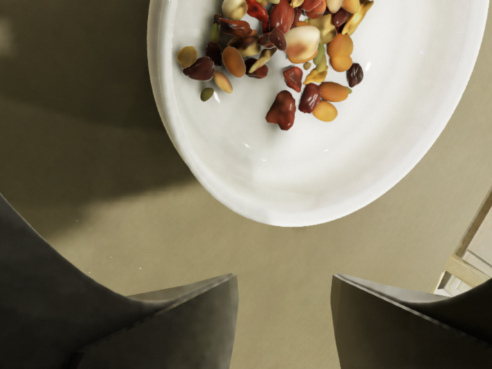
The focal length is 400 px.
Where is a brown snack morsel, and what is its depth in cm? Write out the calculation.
Pixel: (193, 66)
Endpoints: (204, 81), (218, 44)
Span in the image = sqrt((218 - 204)^2 + (81 - 44)^2) = 40 px
Physical span ≈ 1.9 cm
Depth = focal length * physical span / span in the image = 400 * 1.9 / 40 = 19.0 cm
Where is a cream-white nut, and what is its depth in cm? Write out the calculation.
Pixel: (299, 47)
Endpoints: (302, 25), (302, 59)
Span in the image = 59 - 25 = 34 px
Physical span ≈ 1.7 cm
Depth = focal length * physical span / span in the image = 400 * 1.7 / 34 = 20.0 cm
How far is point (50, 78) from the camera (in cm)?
17.7
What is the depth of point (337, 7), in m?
0.200
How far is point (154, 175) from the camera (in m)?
0.225
